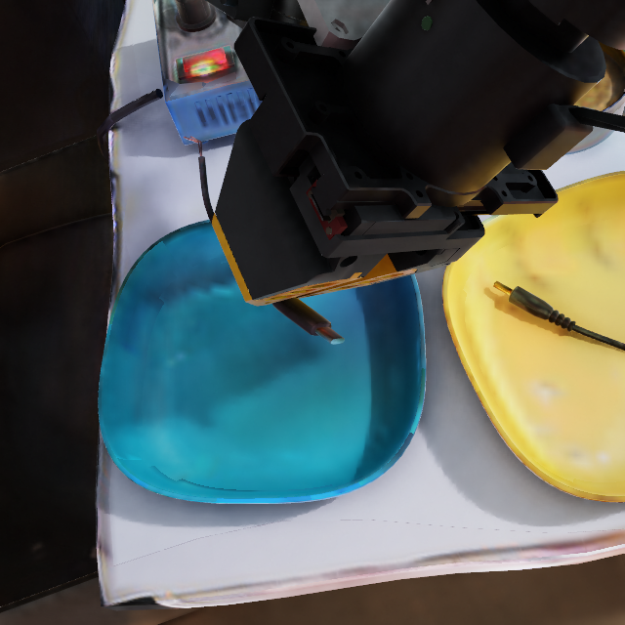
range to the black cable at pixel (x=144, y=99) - 41.3 centimetres
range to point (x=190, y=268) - 37.0 centimetres
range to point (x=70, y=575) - 69.8 centimetres
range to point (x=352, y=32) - 21.7 centimetres
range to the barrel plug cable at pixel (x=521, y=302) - 33.9 centimetres
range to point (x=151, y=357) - 35.4 centimetres
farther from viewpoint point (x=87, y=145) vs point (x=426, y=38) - Point (x=87, y=145)
